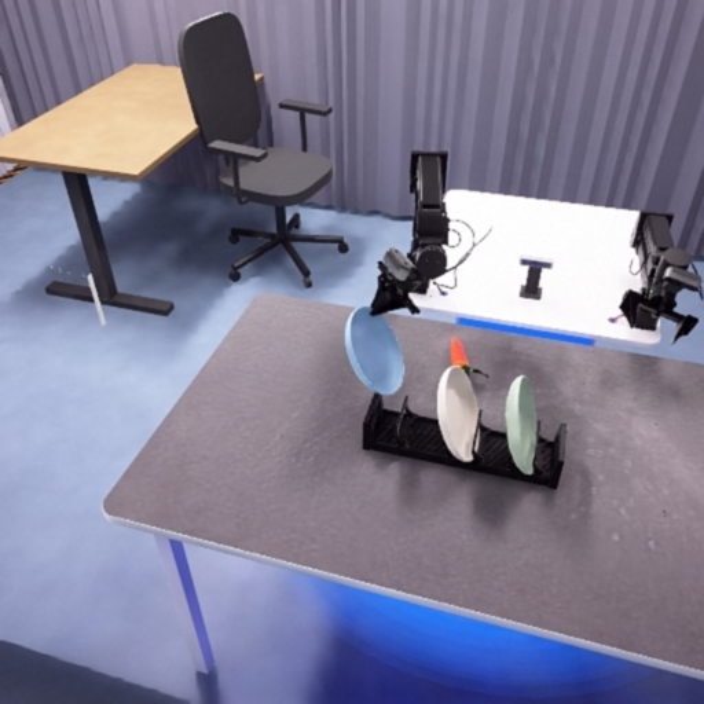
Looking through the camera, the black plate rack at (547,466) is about 142 cm away.
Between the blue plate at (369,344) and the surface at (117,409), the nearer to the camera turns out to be the blue plate at (369,344).
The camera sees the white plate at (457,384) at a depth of 147 cm.
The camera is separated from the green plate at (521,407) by 145 cm.
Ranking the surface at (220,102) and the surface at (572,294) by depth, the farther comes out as the surface at (220,102).
